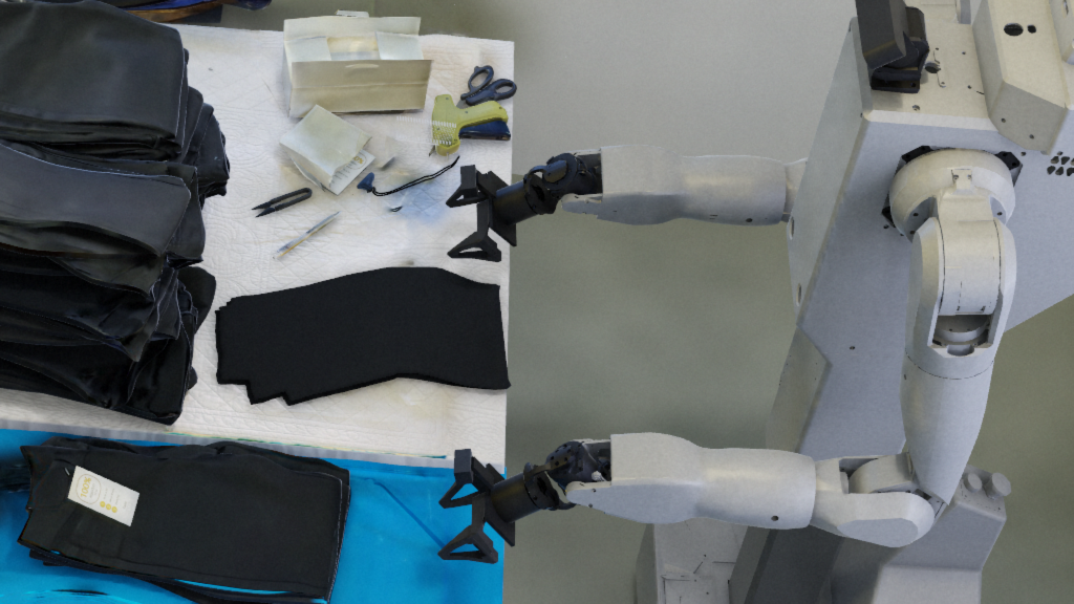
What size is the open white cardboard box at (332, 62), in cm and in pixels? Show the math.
Physical span ≈ 22.9 cm
Opposite edges: (282, 66), (422, 56)
Span in pixels = √((422 − 282)² + (66 − 56)²) = 140 px
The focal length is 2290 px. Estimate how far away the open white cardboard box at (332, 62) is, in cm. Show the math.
Distance from the camera = focal length × physical span / span in pixels = 2290 × 22.9 / 140 = 374.6 cm
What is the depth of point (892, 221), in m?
2.950
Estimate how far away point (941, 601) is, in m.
3.670
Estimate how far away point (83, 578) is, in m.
3.176
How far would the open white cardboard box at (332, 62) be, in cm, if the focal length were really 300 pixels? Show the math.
Distance from the camera = focal length × physical span / span in pixels = 300 × 22.9 / 140 = 49.1 cm
